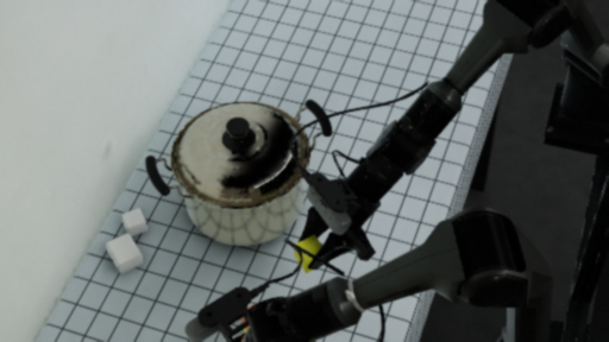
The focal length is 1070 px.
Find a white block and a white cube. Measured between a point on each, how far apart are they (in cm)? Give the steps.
White block: pixel (123, 249), depth ≈ 169.6 cm
White cube: pixel (137, 221), depth ≈ 173.1 cm
Difference across the image ≈ 4.7 cm
Depth difference = 173.1 - 169.6 = 3.5 cm
Distance = √(difference across the image² + depth difference²) = √(4.7² + 3.5²) = 5.9 cm
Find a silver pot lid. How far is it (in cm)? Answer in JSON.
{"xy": [230, 162], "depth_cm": 163.7}
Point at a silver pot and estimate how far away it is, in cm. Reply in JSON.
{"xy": [221, 219], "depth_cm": 166.8}
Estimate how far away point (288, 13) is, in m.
2.07
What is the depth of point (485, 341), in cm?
245.7
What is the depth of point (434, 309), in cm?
251.5
